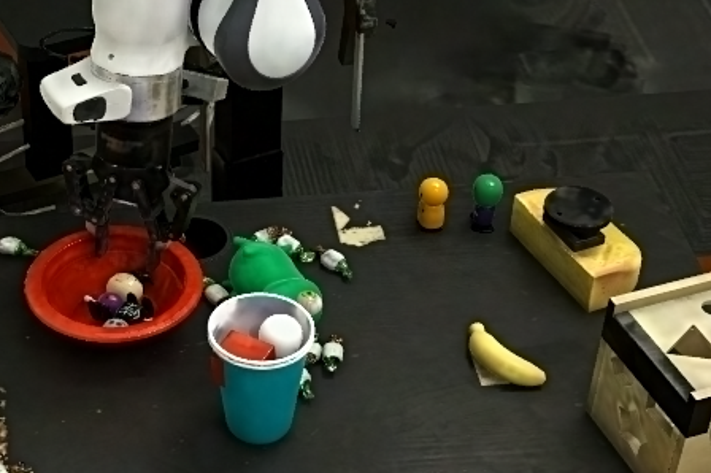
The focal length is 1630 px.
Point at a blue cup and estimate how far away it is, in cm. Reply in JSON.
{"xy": [259, 389], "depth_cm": 146.3}
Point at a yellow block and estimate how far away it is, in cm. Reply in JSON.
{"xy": [562, 232], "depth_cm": 167.2}
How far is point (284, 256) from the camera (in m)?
1.66
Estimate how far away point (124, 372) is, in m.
1.61
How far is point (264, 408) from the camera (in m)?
1.49
